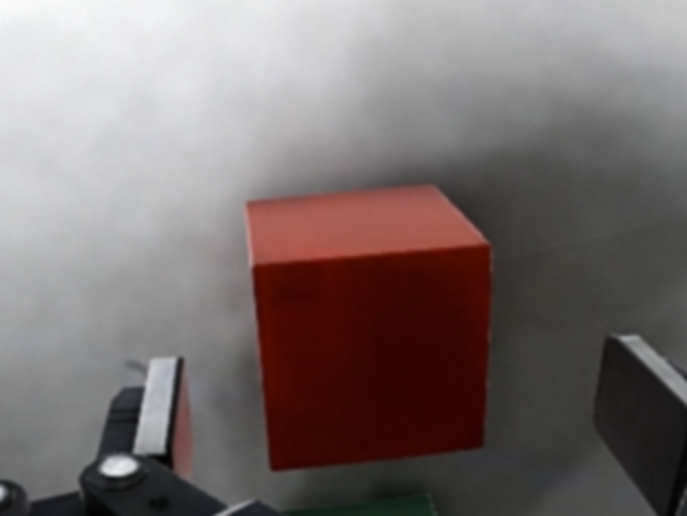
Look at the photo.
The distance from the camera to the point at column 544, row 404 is 23.9 centimetres.
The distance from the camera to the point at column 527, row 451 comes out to 24.4 centimetres.
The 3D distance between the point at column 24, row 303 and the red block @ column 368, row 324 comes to 9.8 centimetres.
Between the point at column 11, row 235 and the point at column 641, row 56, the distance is 17.4 centimetres.
